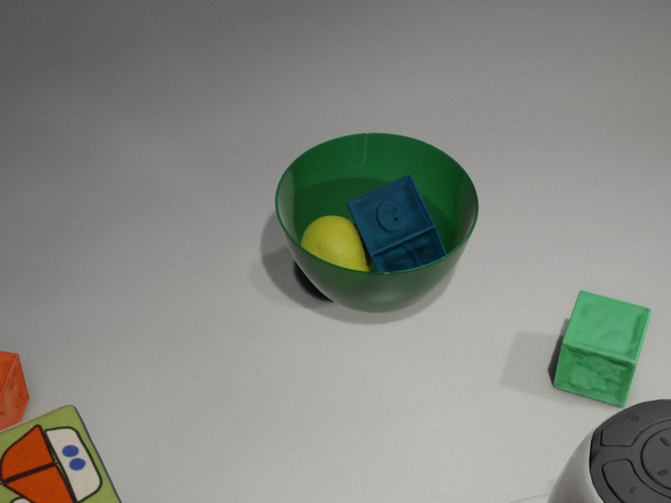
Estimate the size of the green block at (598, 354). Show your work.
Physical size ≈ 7.5 cm
Endpoints: (587, 397), (614, 299)
Size in the image = √((614 - 587)² + (397 - 299)²) = 102 px
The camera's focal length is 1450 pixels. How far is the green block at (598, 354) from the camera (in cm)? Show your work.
Distance from the camera = focal length · physical size / size in the image = 1450 · 7.5 / 102 = 106.6 cm
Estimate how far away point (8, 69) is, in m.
1.314
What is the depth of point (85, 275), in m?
1.145
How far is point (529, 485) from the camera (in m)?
1.017
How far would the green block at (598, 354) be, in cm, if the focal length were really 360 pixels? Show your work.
Distance from the camera = focal length · physical size / size in the image = 360 · 7.5 / 102 = 26.5 cm
